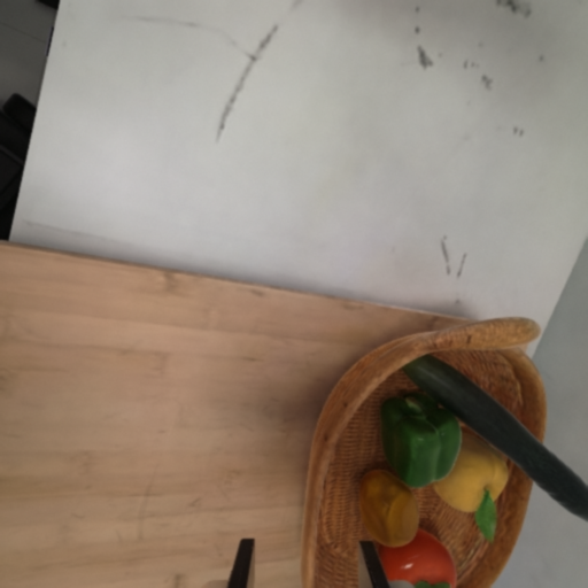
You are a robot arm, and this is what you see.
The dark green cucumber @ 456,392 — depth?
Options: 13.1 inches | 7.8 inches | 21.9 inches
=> 13.1 inches
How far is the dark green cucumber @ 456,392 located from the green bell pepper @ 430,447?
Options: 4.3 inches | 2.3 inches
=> 2.3 inches
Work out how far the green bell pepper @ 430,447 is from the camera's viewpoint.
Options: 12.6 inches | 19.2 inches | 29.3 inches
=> 12.6 inches
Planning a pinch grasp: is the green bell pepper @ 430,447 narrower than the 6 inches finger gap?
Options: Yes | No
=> Yes
